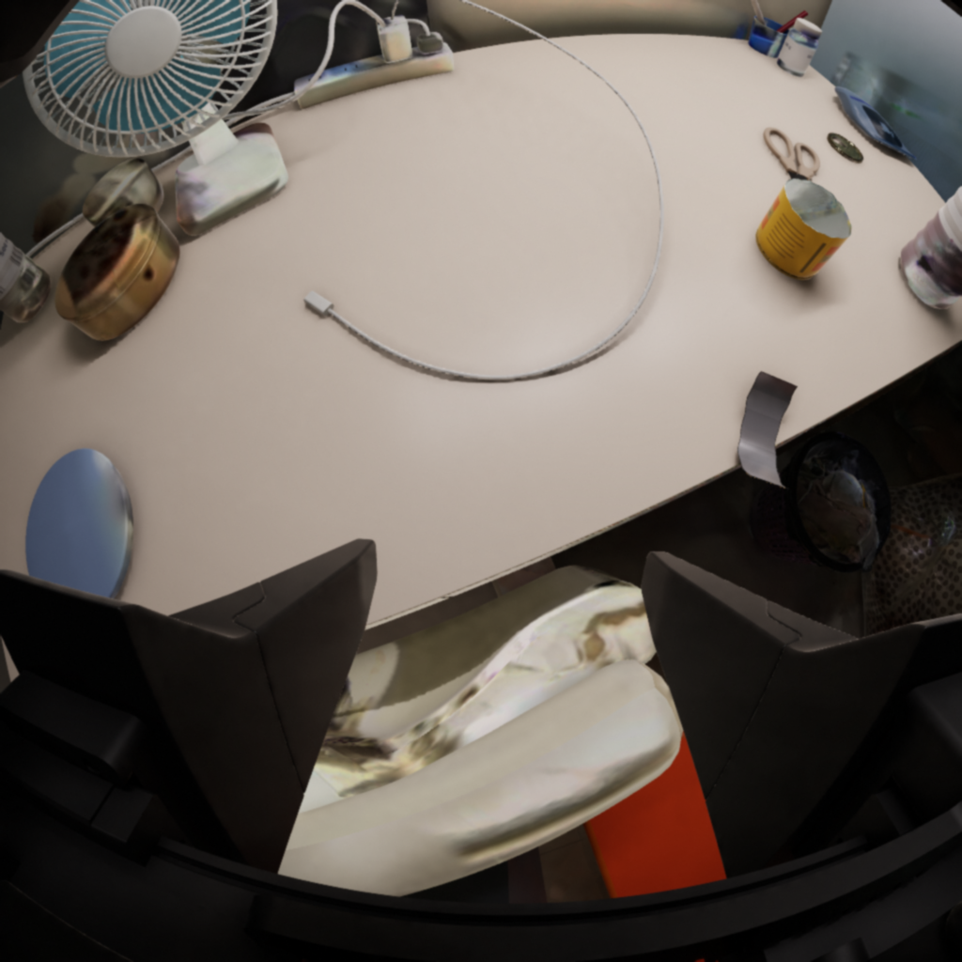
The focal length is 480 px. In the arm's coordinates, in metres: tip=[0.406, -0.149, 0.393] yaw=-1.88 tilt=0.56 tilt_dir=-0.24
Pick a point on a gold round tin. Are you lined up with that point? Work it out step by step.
Gold round tin: pixel (166, 245)
Where the gripper would land: (500, 586)
Error right in the image ≈ -0.294 m
Error up in the image ≈ 0.246 m
Image right, in the arm's axes = (cos(yaw), sin(yaw)) = (cos(-1.88), sin(-1.88)) = (-0.304, -0.953)
Image up, in the arm's axes = (-sin(yaw), cos(yaw)) = (0.953, -0.304)
Move = error right × image right + error up × image up = -0.294 × (-0.304, -0.953) + 0.246 × (0.953, -0.304) = (0.324, 0.205) m
New position = tip + move = (0.406, -0.149) + (0.324, 0.205) = (0.730, 0.056) m
Distance to move = √(0.324² + 0.205²) = 0.383 m
Lined up (within 0.02 m)? 0.383 ≥ 0.02, so no
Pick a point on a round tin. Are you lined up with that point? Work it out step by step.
Round tin: pixel (137, 226)
Where the gripper would land: (500, 586)
Error right in the image ≈ -0.315 m
Error up in the image ≈ 0.253 m
Image right, in the arm's axes = (cos(yaw), sin(yaw)) = (cos(-1.88), sin(-1.88)) = (-0.304, -0.953)
Image up, in the arm's axes = (-sin(yaw), cos(yaw)) = (0.953, -0.304)
Move = error right × image right + error up × image up = -0.315 × (-0.304, -0.953) + 0.253 × (0.953, -0.304) = (0.337, 0.223) m
New position = tip + move = (0.406, -0.149) + (0.337, 0.223) = (0.743, 0.074) m
Distance to move = √(0.337² + 0.223²) = 0.404 m
Lined up (within 0.02 m)? 0.404 ≥ 0.02, so no
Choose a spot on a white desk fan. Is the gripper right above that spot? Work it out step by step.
White desk fan: pixel (223, 192)
Where the gripper would land: (500, 586)
Error right in the image ≈ -0.257 m
Error up in the image ≈ 0.304 m
Image right, in the arm's axes = (cos(yaw), sin(yaw)) = (cos(-1.88), sin(-1.88)) = (-0.304, -0.953)
Image up, in the arm's axes = (-sin(yaw), cos(yaw)) = (0.953, -0.304)
Move = error right × image right + error up × image up = -0.257 × (-0.304, -0.953) + 0.304 × (0.953, -0.304) = (0.368, 0.153) m
New position = tip + move = (0.406, -0.149) + (0.368, 0.153) = (0.774, 0.004) m
Distance to move = √(0.368² + 0.153²) = 0.399 m
Lined up (within 0.02 m)? 0.399 ≥ 0.02, so no
